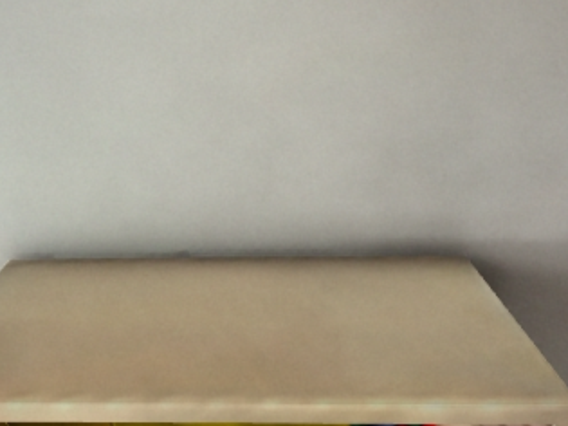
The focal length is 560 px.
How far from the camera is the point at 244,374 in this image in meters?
0.111

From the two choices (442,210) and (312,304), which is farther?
(442,210)

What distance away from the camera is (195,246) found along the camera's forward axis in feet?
0.519

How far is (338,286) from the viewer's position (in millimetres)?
145

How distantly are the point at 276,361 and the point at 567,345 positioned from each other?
0.107 m

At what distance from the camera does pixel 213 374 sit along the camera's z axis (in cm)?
11.1

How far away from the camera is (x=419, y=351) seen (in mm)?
121

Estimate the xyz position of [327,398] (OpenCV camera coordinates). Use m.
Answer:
(0.008, 0.035, 0.106)

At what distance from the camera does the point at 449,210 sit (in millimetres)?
159

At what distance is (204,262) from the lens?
0.156 m

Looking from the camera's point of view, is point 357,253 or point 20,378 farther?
point 357,253

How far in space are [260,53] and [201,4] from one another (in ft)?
0.060

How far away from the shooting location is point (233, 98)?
0.472 ft

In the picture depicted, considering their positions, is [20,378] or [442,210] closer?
[20,378]

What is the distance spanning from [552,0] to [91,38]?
0.363 ft

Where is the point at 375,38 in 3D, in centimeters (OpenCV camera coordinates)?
(2.2, -4.2, 14.1)

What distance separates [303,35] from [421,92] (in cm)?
3.3

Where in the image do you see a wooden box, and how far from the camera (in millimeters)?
(422, 307), 137 millimeters
